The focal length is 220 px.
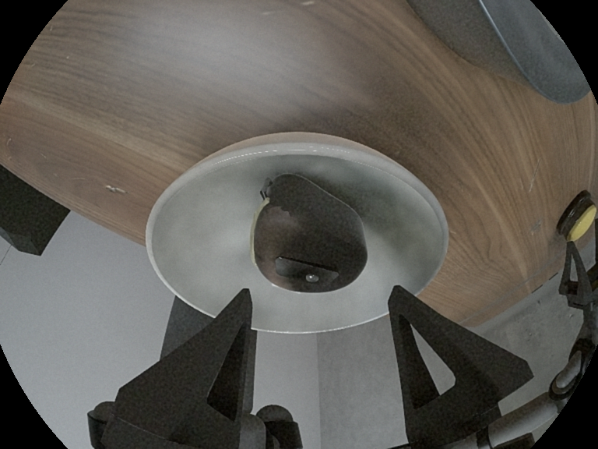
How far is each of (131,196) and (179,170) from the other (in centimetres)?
5.5

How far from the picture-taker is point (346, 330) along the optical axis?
104.4cm

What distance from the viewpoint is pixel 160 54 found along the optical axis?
0.072 meters

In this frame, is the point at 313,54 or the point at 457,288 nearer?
the point at 313,54

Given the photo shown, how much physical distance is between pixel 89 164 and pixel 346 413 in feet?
3.976

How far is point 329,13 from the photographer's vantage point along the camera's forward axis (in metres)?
0.065

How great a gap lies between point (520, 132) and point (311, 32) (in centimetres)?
15.8

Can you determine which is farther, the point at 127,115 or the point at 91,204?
the point at 91,204

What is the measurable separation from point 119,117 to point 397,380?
1.026 metres

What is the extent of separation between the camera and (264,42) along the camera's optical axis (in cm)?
7.6

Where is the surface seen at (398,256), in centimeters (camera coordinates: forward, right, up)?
(12.4, 6.0, -2.0)

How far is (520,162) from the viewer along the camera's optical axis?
11.1cm

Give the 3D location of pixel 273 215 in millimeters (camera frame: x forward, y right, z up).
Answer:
(94, -11, 4)

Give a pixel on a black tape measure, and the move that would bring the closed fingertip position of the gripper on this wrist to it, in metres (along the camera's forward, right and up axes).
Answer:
(311,220), offset (-0.009, -0.007, 0.038)

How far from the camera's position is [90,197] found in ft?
0.436

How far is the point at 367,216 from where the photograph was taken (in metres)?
0.131

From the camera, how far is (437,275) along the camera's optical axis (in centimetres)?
22.4

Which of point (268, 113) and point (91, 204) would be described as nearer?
point (268, 113)
